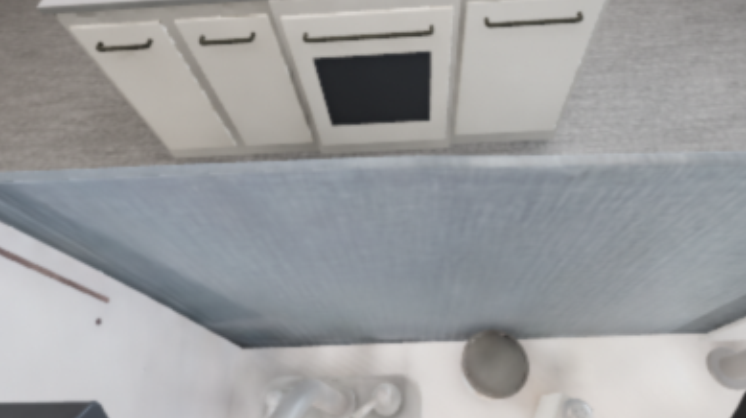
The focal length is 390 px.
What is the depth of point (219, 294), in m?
0.307
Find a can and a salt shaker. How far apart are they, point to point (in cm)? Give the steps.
Can: at (484, 367), depth ≈ 37.1 cm
Salt shaker: at (553, 403), depth ≈ 34.0 cm
Offset in the image plane ≈ 5.7 cm
Depth offset = 37.1 - 34.0 = 3.1 cm
Straight-line distance = √(offset in the image plane² + depth offset²) = √(5.7² + 3.1²) = 6.5 cm
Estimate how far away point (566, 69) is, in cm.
96.9
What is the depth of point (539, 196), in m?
0.190
